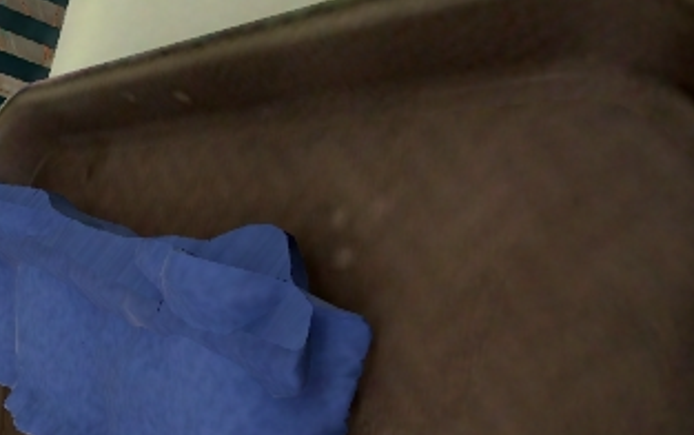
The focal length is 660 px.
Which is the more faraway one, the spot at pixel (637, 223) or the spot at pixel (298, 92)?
The spot at pixel (298, 92).

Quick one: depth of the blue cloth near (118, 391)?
About 7.4 inches.

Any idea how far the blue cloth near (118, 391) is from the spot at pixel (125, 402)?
About 0.2 inches.

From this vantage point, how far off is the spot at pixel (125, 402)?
About 7.3 inches.

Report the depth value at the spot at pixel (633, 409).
About 4.9 inches.

